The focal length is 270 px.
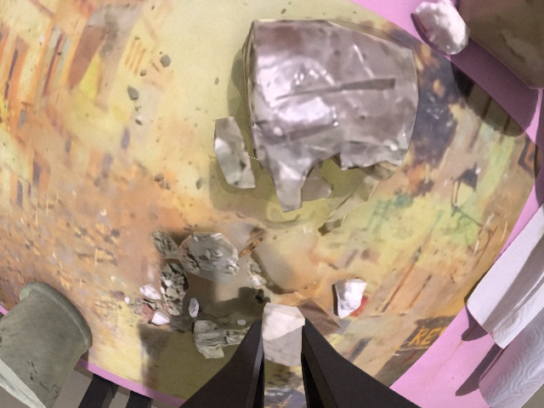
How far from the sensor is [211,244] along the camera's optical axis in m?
0.141

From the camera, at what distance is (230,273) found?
5.88 inches

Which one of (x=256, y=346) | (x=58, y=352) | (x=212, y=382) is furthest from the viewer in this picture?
(x=58, y=352)

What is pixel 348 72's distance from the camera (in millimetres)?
77

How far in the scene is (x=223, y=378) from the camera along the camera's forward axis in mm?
57

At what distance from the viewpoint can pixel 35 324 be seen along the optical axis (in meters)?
0.120

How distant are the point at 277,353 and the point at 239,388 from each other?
0.160 feet

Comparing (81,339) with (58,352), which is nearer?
(58,352)

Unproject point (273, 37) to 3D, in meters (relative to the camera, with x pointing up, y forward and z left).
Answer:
(0.055, 0.077, 0.000)

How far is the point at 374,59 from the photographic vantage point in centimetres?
7.8

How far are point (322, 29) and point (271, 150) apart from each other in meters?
0.047

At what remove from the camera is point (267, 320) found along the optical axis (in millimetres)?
94

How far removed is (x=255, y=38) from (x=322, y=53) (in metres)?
0.024

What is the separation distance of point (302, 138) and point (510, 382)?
1.079 feet

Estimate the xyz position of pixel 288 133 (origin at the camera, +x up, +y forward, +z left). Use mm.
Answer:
(22, 82, -5)

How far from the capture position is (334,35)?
0.077 m

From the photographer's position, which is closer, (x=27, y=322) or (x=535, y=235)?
(x=27, y=322)
